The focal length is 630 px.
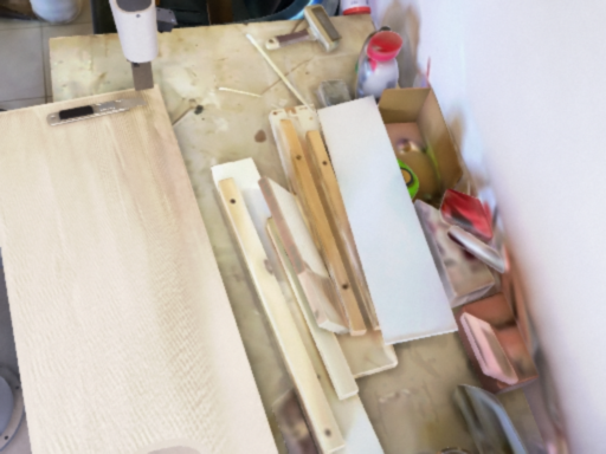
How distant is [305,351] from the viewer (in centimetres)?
82.0

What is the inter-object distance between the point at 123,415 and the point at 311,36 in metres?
0.720

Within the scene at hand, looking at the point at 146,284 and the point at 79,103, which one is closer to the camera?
the point at 146,284

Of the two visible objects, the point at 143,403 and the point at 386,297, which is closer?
the point at 143,403

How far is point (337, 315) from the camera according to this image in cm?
83.5

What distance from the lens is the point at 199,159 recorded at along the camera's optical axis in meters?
0.990

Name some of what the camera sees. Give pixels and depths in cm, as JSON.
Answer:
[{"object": "white panel", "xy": [391, 257], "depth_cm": 87.2}, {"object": "board offcut", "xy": [315, 287], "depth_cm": 81.4}, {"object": "pink block", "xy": [502, 365], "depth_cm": 81.0}]

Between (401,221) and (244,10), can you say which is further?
(244,10)

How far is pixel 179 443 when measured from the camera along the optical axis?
0.301 metres

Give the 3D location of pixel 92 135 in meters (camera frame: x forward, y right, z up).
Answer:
(0.968, -0.322, 0.140)

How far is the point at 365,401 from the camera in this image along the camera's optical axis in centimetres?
83.0

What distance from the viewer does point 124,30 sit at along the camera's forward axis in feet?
2.530

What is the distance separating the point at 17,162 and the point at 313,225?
17.48 inches

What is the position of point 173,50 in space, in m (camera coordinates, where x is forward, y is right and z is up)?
(1.097, -0.225, 0.307)

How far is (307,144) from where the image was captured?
1.009m

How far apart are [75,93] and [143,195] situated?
239 millimetres

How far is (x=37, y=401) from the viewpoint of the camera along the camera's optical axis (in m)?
0.765

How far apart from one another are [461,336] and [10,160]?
0.700 m
